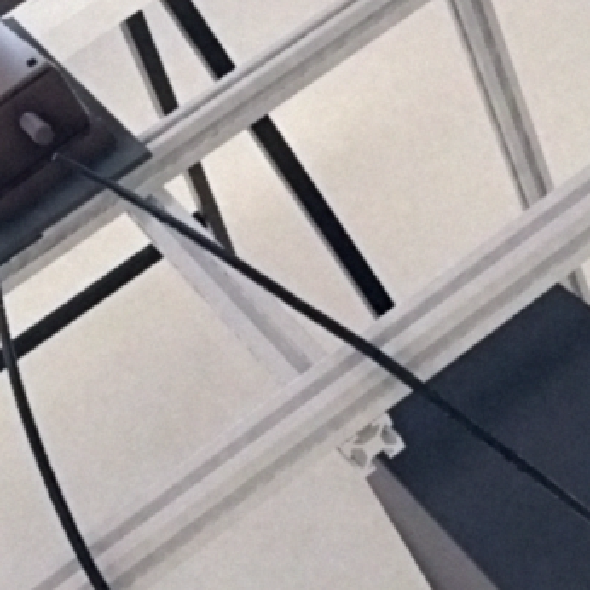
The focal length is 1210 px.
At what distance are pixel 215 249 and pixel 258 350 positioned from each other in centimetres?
4.7

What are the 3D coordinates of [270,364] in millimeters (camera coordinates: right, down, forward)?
(-9, 26, 460)

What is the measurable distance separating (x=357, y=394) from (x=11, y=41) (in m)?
0.279

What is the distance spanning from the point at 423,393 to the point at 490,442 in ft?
0.093

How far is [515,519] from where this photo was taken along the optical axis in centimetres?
63.2

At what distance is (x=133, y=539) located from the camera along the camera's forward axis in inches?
15.54

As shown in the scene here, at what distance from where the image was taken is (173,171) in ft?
1.900

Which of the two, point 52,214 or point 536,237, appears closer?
point 536,237

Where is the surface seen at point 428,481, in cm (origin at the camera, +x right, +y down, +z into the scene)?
(7.5, 10.5, 67.3)

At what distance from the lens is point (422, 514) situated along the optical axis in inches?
26.83

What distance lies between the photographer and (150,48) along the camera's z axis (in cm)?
122.0

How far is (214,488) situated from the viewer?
39.7 centimetres

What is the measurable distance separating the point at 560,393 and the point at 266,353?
0.271m

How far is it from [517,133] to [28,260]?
1.197 ft

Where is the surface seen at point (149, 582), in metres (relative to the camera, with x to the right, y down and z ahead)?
(-0.049, 0.096, 0.402)

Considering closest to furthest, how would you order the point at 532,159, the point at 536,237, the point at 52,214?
the point at 536,237 → the point at 52,214 → the point at 532,159

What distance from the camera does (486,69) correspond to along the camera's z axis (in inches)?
29.61

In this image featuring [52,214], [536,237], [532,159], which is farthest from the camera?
[532,159]

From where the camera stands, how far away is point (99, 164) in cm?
56.6

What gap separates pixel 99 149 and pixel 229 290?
0.109 meters

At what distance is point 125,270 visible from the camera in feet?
5.210
